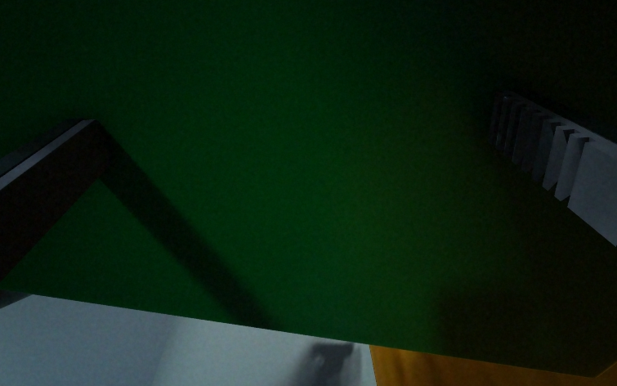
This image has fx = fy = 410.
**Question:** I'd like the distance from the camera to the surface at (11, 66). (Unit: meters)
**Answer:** The camera is 0.086 m from the surface at (11, 66).

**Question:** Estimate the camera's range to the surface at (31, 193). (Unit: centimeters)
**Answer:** Estimated at 6.9 cm.

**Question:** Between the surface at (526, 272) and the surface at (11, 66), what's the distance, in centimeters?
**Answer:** About 14.9 cm apart.

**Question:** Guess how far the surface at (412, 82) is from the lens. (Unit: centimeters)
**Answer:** The depth is 9.3 cm.

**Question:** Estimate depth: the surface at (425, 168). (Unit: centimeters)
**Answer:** Roughly 10.6 cm.

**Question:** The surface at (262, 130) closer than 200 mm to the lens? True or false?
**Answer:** True.

